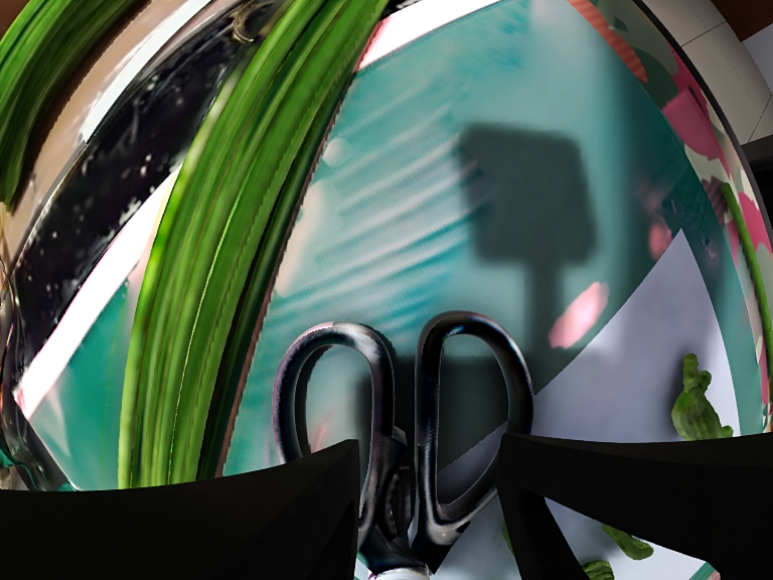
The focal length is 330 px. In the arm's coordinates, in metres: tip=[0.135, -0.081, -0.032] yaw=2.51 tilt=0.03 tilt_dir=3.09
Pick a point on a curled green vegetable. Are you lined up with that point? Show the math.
Curled green vegetable: pixel (692, 418)
Going straight down, the gripper lands at: (417, 417)
Gap right in the picture: about 0.128 m
Gap up in the picture: about -0.019 m
Picture right, in the arm's axes = (cos(yaw), sin(yaw)) = (cos(2.51), sin(2.51)) = (-0.807, 0.590)
Picture up, in the arm's axes = (-sin(yaw), cos(yaw)) = (-0.590, -0.807)
Move = gap right * picture right + gap up * picture up = 0.128 * (-0.807, 0.590) + (-0.019) * (-0.590, -0.807) = (-0.092, 0.091) m
Target = tip + move = (0.135, -0.081) + (-0.092, 0.091) = (0.043, 0.010) m
Length of the move = sqrt((-0.092)^2 + 0.091^2) = 0.129 m
Lined up (within 0.02 m)? 0.129 >= 0.02, so no
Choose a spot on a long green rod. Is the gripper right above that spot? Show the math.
Long green rod: pixel (306, 82)
Going straight down, the gripper lands at: (417, 417)
Gap right in the picture: about -0.033 m
Gap up in the picture: about 0.102 m
Picture right, in the arm's axes = (cos(yaw), sin(yaw)) = (cos(2.51), sin(2.51)) = (-0.807, 0.590)
Picture up, in the arm's axes = (-sin(yaw), cos(yaw)) = (-0.590, -0.807)
Move = gap right * picture right + gap up * picture up = -0.033 * (-0.807, 0.590) + 0.102 * (-0.590, -0.807) = (-0.034, -0.102) m
Target = tip + move = (0.135, -0.081) + (-0.034, -0.102) = (0.101, -0.183) m
Length of the move = sqrt((-0.034)^2 + (-0.102)^2) = 0.108 m
Lined up (within 0.02 m)? 0.108 >= 0.02, so no
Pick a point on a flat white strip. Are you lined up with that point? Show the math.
Flat white strip: pixel (147, 49)
Going straight down, the gripper lands at: (417, 417)
Gap right in the picture: about -0.114 m
Gap up in the picture: about 0.146 m
Picture right, in the arm's axes = (cos(yaw), sin(yaw)) = (cos(2.51), sin(2.51)) = (-0.807, 0.590)
Picture up, in the arm's axes = (-sin(yaw), cos(yaw)) = (-0.590, -0.807)
Move = gap right * picture right + gap up * picture up = -0.114 * (-0.807, 0.590) + 0.146 * (-0.590, -0.807) = (0.006, -0.185) m
Target = tip + move = (0.135, -0.081) + (0.006, -0.185) = (0.141, -0.266) m
Length of the move = sqrt(0.006^2 + (-0.185)^2) = 0.185 m
Lined up (within 0.02 m)? 0.185 >= 0.02, so no
